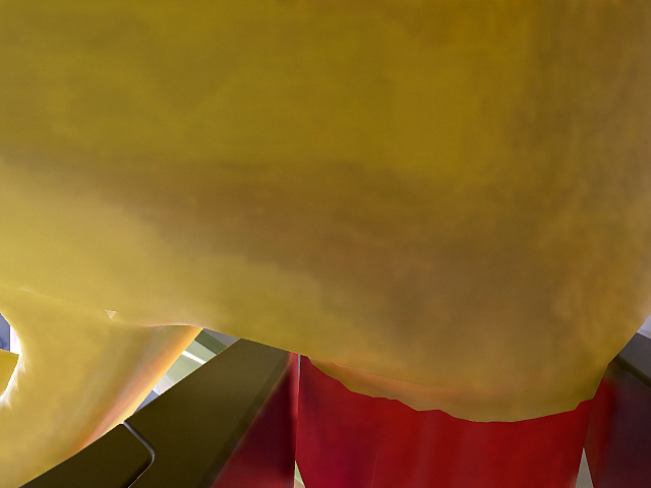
depth reading for the surface at x=552, y=140 (mm)	62
the surface at x=569, y=316 range from camera (mm)	74
range to the surface at x=592, y=270 (mm)	70
camera distance the surface at x=47, y=441 minus the surface at x=81, y=9 (mm)	45
the surface at x=560, y=343 camera distance (mm)	77
